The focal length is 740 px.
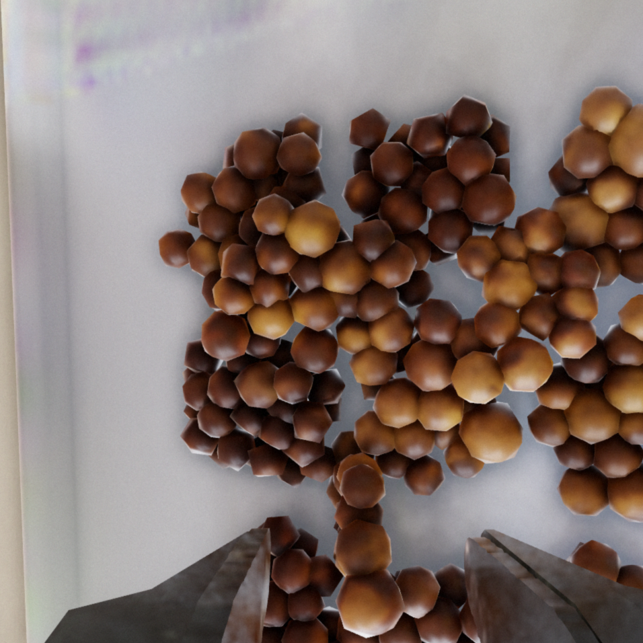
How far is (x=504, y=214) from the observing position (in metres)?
0.100

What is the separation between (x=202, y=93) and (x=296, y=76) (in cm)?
1.6

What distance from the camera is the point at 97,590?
134 millimetres

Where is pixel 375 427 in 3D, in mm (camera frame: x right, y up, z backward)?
(8, -16, -110)

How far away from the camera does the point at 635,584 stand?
0.325 ft

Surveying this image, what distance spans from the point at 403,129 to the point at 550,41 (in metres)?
0.024

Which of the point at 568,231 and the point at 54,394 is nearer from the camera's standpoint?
the point at 568,231

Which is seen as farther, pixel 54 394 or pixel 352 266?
pixel 54 394

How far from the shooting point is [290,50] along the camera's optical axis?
0.116m

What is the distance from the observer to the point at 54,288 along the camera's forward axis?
0.130m

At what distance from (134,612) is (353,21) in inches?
3.57

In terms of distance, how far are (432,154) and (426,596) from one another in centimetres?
6.2

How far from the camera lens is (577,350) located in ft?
0.318

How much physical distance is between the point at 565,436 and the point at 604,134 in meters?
0.041

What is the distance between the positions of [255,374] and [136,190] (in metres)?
0.040

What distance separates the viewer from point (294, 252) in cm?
10.3

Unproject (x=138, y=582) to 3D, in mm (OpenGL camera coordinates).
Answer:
(-32, -46, -132)

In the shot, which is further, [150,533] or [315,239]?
[150,533]

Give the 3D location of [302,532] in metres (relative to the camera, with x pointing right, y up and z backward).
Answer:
(-0.003, -0.033, -0.117)

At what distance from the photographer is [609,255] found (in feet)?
0.329

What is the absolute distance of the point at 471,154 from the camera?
0.325ft
